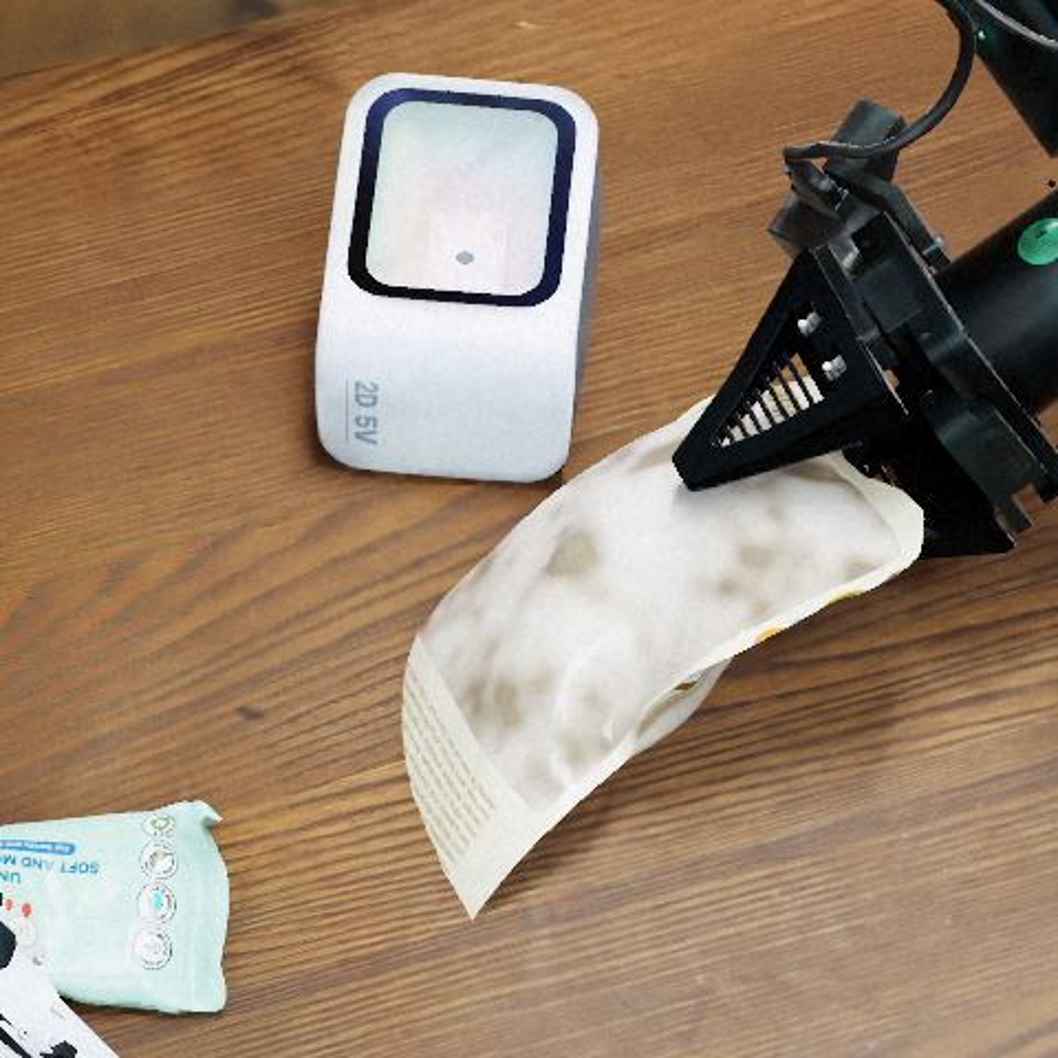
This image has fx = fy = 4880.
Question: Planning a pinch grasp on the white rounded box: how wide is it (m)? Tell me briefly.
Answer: The span of the white rounded box from edge to edge is 0.09 m.

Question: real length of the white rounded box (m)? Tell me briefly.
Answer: The real-world length of the white rounded box comes to approximately 0.14 m.

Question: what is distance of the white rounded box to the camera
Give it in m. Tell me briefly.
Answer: The range from the camera to the white rounded box is 1.72 m.

